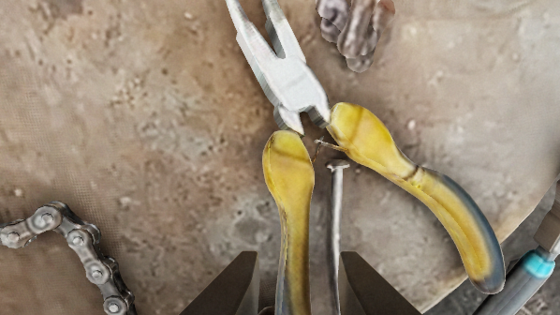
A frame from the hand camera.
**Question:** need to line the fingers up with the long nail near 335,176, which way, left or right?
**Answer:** right

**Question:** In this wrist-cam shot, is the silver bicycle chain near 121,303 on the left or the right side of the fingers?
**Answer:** left

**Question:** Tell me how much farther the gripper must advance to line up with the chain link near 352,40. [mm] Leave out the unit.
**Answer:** 36

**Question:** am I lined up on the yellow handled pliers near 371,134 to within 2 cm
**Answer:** no

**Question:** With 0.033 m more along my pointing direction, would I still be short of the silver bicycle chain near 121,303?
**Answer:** no

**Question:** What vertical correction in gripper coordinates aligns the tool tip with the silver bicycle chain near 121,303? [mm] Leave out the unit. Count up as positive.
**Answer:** -31

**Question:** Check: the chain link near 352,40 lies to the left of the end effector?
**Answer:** no

